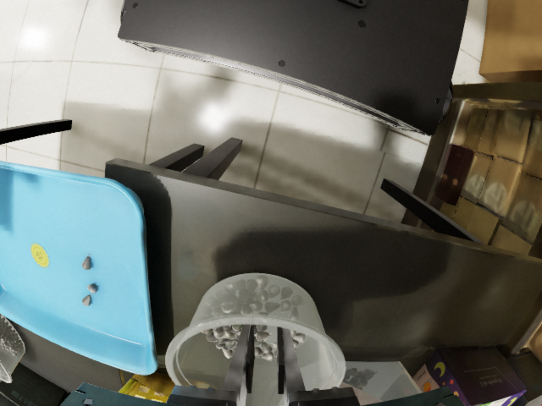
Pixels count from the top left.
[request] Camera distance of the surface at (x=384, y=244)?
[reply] ~7.6in
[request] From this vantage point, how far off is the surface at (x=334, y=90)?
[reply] ~14.7in
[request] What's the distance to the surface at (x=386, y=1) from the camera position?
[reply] ~12.6in
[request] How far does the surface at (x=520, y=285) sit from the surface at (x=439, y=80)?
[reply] ~13.0in
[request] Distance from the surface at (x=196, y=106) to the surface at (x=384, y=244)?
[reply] ~22.8in
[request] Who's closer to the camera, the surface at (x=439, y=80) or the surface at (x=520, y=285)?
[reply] the surface at (x=520, y=285)
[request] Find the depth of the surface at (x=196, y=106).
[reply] ~24.8in
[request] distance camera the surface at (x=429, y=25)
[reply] ~13.0in
